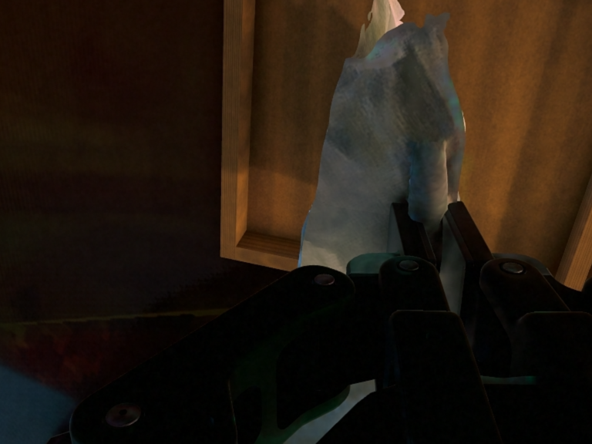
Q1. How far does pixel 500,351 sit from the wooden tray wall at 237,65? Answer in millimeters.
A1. Around 181mm, point to point.

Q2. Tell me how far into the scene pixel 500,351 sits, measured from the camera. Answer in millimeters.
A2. Roughly 128mm from the viewpoint.

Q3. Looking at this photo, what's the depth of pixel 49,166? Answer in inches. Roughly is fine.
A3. It's 14in away.

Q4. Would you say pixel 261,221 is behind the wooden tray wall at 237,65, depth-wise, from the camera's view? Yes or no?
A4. Yes

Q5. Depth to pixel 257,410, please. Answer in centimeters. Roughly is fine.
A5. Depth: 11cm.

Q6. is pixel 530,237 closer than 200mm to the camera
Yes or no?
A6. No

